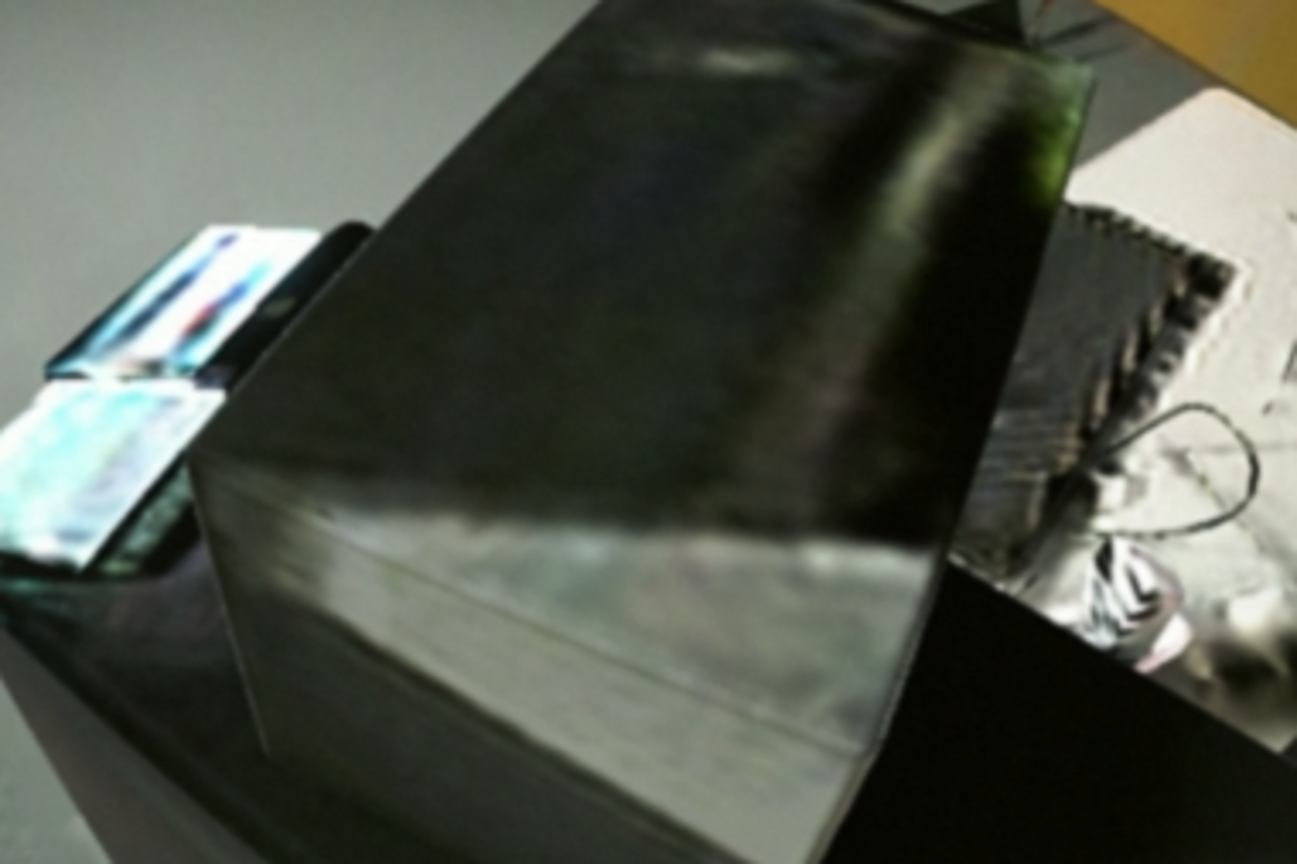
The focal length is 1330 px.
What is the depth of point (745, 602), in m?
0.21
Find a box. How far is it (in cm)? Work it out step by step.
Position in the image: (704, 268)
Endpoints: (310, 302), (955, 537)
Apparent size = √((955 - 310)² + (537 - 302)²) = 686 px
True size ≈ 12.8 cm
Depth = focal length · true size / apparent size = 1330 · 12.8 / 686 = 24.8 cm
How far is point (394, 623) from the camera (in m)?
0.23
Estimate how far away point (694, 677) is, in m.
0.20
